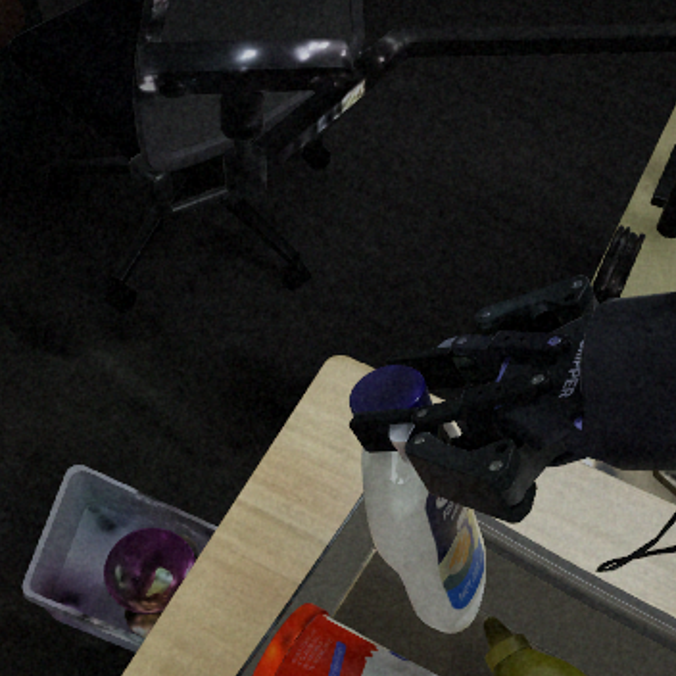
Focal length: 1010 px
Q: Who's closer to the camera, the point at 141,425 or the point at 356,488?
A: point at 356,488
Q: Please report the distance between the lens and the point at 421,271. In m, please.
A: 2.28
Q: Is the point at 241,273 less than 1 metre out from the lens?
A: No.
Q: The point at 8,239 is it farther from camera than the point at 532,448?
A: Yes.
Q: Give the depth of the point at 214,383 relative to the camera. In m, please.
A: 2.09
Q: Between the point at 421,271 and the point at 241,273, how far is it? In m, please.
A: 0.41
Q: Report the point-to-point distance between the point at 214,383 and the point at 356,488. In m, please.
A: 1.31
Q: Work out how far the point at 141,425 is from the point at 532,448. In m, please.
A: 1.68
